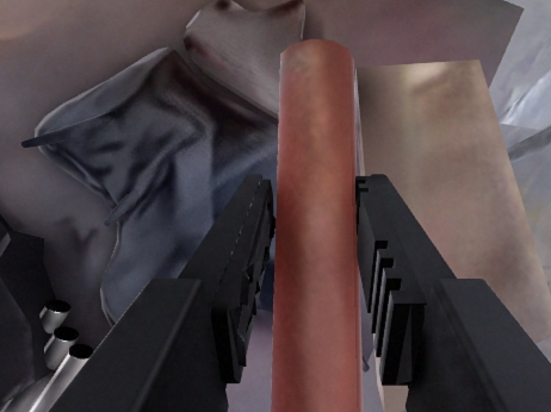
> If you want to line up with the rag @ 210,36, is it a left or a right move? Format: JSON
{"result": "left"}
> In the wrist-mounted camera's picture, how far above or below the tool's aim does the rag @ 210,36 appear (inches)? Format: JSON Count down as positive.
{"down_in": -1.6}
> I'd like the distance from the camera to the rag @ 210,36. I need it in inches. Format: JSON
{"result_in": 8.0}
